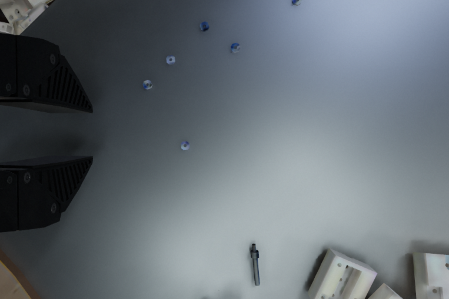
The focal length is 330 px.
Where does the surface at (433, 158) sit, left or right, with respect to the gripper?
right
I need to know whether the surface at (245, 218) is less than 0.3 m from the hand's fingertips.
yes
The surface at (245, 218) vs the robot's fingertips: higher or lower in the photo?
lower
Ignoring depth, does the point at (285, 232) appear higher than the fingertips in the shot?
no
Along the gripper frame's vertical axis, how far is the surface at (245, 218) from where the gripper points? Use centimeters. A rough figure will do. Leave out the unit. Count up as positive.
-6
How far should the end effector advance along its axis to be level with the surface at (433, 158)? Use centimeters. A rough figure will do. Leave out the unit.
4
